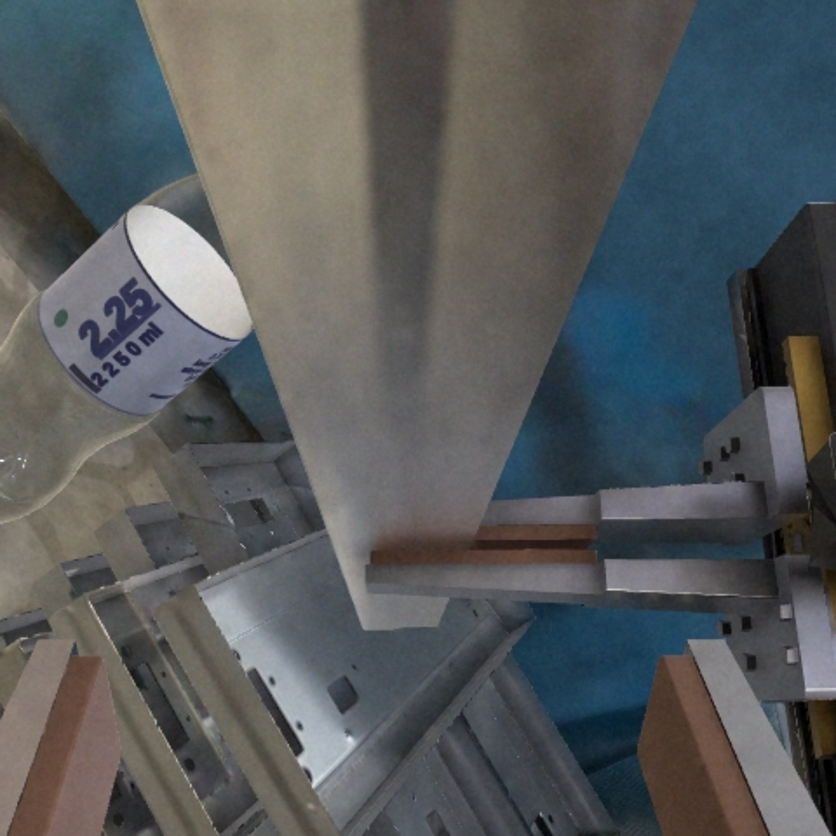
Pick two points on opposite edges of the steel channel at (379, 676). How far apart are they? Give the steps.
Physical size: about 15.1 cm
Edge pixels: (299, 538), (426, 757)
Apparent size = sqrt((426 - 299)^2 + (757 - 538)^2) = 253 px
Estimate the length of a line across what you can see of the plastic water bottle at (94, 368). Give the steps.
Physical size: about 10.7 cm
Edge pixels: (33, 298), (144, 425)
Apparent size = sqrt((144 - 33)^2 + (425 - 298)^2) = 169 px
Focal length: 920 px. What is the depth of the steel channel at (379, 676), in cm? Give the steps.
Distance = focal length * physical size / apparent size = 920 * 15.1 / 253 = 54.9 cm
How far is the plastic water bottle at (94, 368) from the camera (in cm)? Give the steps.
Distance = focal length * physical size / apparent size = 920 * 10.7 / 169 = 58.2 cm
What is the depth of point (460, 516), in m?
0.165
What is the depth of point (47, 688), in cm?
8.7
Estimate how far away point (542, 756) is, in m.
0.726
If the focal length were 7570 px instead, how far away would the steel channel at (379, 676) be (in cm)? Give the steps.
Distance = focal length * physical size / apparent size = 7570 * 15.1 / 253 = 451.8 cm
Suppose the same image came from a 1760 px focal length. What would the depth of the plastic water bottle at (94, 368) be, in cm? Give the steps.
Distance = focal length * physical size / apparent size = 1760 * 10.7 / 169 = 111.4 cm
